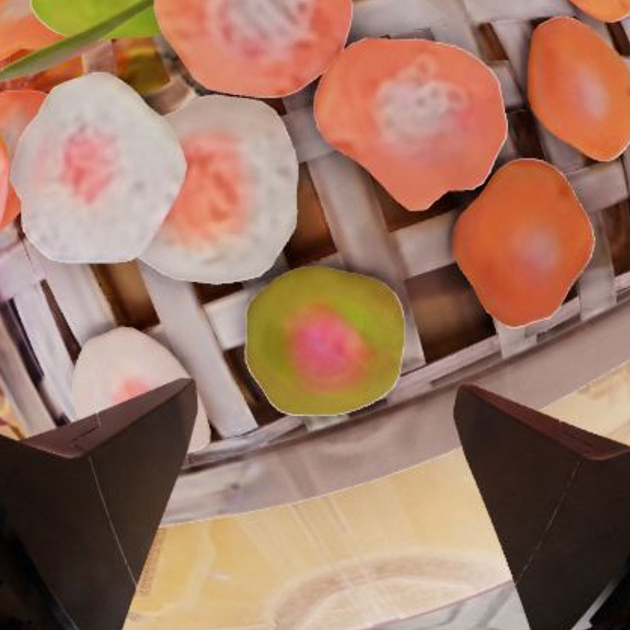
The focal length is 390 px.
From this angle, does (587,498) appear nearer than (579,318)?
Yes

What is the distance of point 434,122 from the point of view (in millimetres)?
122

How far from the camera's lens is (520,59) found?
0.118 m

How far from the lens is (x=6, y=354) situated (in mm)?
142

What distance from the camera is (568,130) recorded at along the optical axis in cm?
11.9

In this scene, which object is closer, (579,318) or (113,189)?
(113,189)

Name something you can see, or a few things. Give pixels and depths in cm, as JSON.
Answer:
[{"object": "orange chip", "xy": [535, 246], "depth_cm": 13.3}, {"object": "white disc", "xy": [246, 190], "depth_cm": 12.6}, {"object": "green cracker", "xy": [323, 315], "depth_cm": 14.0}]

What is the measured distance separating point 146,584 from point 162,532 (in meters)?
0.067

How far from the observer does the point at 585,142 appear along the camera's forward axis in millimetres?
120

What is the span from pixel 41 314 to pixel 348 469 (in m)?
0.150

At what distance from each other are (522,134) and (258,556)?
0.255 m

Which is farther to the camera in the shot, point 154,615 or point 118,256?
point 154,615

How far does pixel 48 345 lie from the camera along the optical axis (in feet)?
0.481

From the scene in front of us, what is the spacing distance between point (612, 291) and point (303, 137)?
0.492 feet

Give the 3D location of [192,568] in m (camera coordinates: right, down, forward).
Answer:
(-0.077, 0.160, 0.204)

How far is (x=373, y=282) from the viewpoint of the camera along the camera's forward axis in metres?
0.137

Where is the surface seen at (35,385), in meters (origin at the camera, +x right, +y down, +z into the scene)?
(-0.128, 0.032, 0.146)

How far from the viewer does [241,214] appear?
0.423 feet
